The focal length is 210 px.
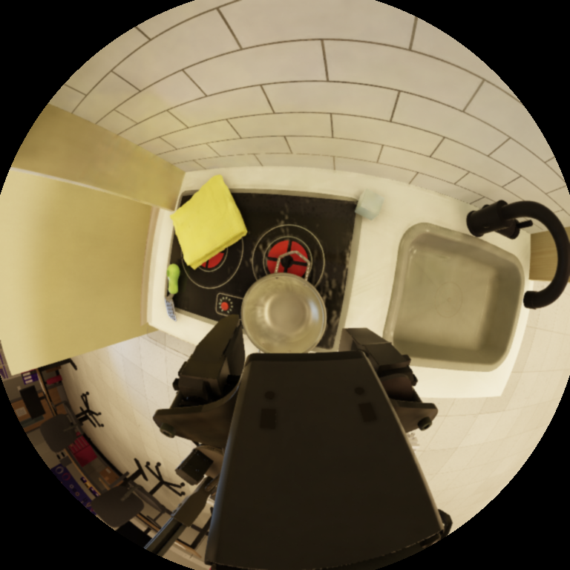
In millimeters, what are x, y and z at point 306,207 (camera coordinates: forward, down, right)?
(239, -95, 27)

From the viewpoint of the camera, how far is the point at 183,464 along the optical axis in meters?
0.178

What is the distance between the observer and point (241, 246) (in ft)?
0.858

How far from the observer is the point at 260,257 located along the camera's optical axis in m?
0.256

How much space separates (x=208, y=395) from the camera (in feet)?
0.211

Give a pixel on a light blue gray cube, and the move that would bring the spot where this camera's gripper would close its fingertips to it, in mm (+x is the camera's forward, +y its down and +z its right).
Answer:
[372,210], offset (86, -109, 89)

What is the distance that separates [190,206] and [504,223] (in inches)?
16.16

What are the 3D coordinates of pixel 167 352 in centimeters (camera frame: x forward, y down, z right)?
(117.7, 45.1, -78.9)

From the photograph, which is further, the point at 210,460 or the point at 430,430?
the point at 430,430

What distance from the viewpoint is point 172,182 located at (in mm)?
267

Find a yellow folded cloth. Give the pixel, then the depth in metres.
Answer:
(219, 214), 0.259 metres

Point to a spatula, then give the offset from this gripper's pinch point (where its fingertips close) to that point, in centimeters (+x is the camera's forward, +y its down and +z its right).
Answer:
[171,313], offset (17.3, 1.6, -18.1)

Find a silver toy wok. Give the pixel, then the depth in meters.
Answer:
[299, 309], 0.247 meters

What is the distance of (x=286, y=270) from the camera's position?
0.249m

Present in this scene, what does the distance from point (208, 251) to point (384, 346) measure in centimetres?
25.1

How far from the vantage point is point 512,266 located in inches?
6.81

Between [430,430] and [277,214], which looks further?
[430,430]

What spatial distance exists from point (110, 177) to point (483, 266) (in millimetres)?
557

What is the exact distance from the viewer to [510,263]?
0.561 feet

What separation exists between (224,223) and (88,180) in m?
0.192

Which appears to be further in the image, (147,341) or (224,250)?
(147,341)
